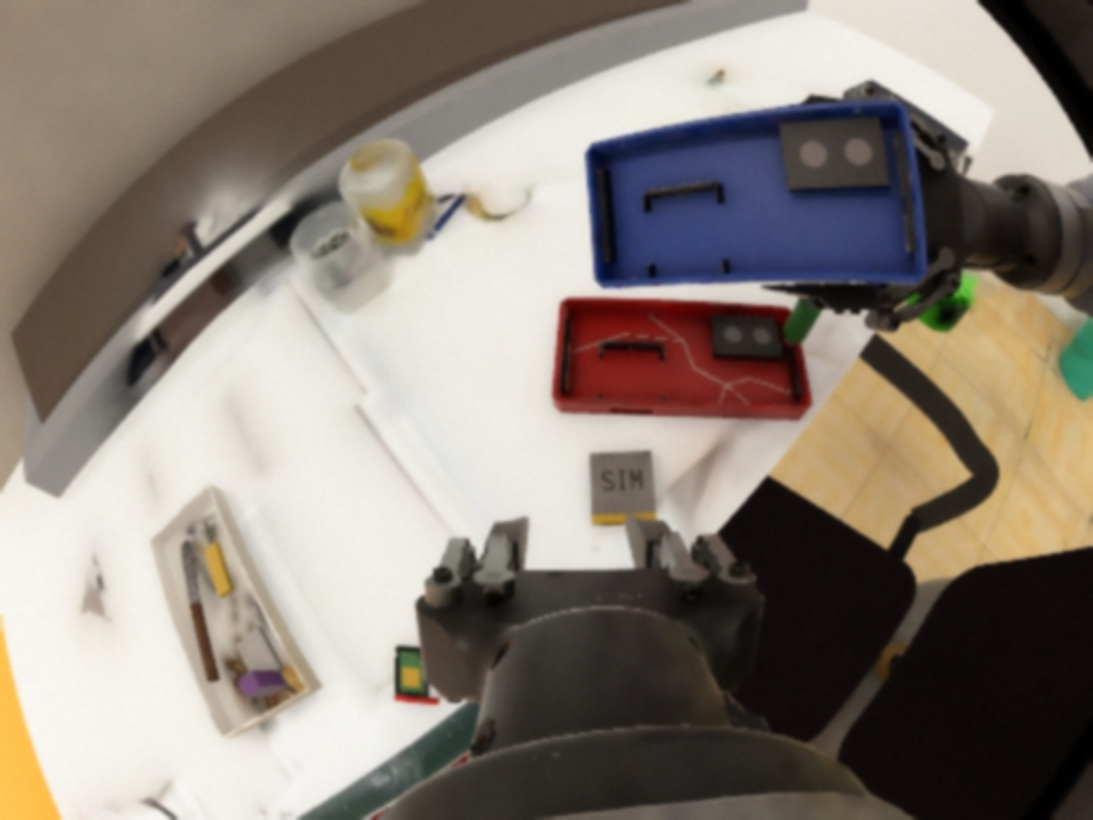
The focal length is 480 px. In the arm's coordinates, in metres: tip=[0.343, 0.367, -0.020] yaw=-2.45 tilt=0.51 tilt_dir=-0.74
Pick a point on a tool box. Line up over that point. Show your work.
Tool box: pixel (242, 616)
Going straight down, the gripper lands at: (580, 538)
Gap right in the picture ≈ -0.237 m
Gap up in the picture ≈ -0.068 m
Picture right, in the arm's axes = (cos(yaw), sin(yaw)) = (cos(-2.45), sin(-2.45)) = (-0.770, -0.638)
Picture up, in the arm's axes = (-sin(yaw), cos(yaw)) = (0.638, -0.770)
Move = gap right × picture right + gap up × picture up = -0.237 × (-0.770, -0.638) + (-0.068) × (0.638, -0.770) = (0.139, 0.204) m
New position = tip + move = (0.343, 0.367) + (0.139, 0.204) = (0.482, 0.571) m
Distance to move = √(0.139² + 0.204²) = 0.247 m
Lined up before the move (within 0.02 m)? 0.247 ≥ 0.02, so no
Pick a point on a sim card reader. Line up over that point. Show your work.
Sim card reader: pixel (613, 472)
Going straight down, the gripper lands at: (580, 538)
Gap right in the picture ≈ 0.021 m
Gap up in the picture ≈ 0.037 m
Picture right, in the arm's axes = (cos(yaw), sin(yaw)) = (cos(-2.45), sin(-2.45)) = (-0.770, -0.638)
Picture up, in the arm's axes = (-sin(yaw), cos(yaw)) = (0.638, -0.770)
Move = gap right × picture right + gap up × picture up = 0.021 × (-0.770, -0.638) + 0.037 × (0.638, -0.770) = (0.007, -0.042) m
New position = tip + move = (0.343, 0.367) + (0.007, -0.042) = (0.350, 0.325) m
Distance to move = √(0.007² + (-0.042)²) = 0.043 m
Lined up before the move (within 0.02 m)? 0.043 ≥ 0.02, so no
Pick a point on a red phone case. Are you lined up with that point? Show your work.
Red phone case: pixel (598, 376)
Going straight down, the gripper lands at: (580, 538)
Gap right in the picture ≈ 0.015 m
Gap up in the picture ≈ 0.107 m
Picture right, in the arm's axes = (cos(yaw), sin(yaw)) = (cos(-2.45), sin(-2.45)) = (-0.770, -0.638)
Picture up, in the arm's axes = (-sin(yaw), cos(yaw)) = (0.638, -0.770)
Move = gap right × picture right + gap up × picture up = 0.015 × (-0.770, -0.638) + 0.107 × (0.638, -0.770) = (0.057, -0.092) m
New position = tip + move = (0.343, 0.367) + (0.057, -0.092) = (0.400, 0.275) m
Distance to move = √(0.057² + (-0.092)²) = 0.108 m
Lined up (within 0.02 m)? 0.108 ≥ 0.02, so no
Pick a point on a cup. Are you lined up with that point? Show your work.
Cup: pixel (321, 257)
Going straight down, the gripper lands at: (580, 538)
Gap right in the picture ≈ -0.209 m
Gap up in the picture ≈ 0.220 m
Picture right, in the arm's axes = (cos(yaw), sin(yaw)) = (cos(-2.45), sin(-2.45)) = (-0.770, -0.638)
Picture up, in the arm's axes = (-sin(yaw), cos(yaw)) = (0.638, -0.770)
Move = gap right × picture right + gap up × picture up = -0.209 × (-0.770, -0.638) + 0.220 × (0.638, -0.770) = (0.301, -0.036) m
New position = tip + move = (0.343, 0.367) + (0.301, -0.036) = (0.644, 0.331) m
Distance to move = √(0.301² + (-0.036)²) = 0.303 m
Lined up (within 0.02 m)? 0.303 ≥ 0.02, so no
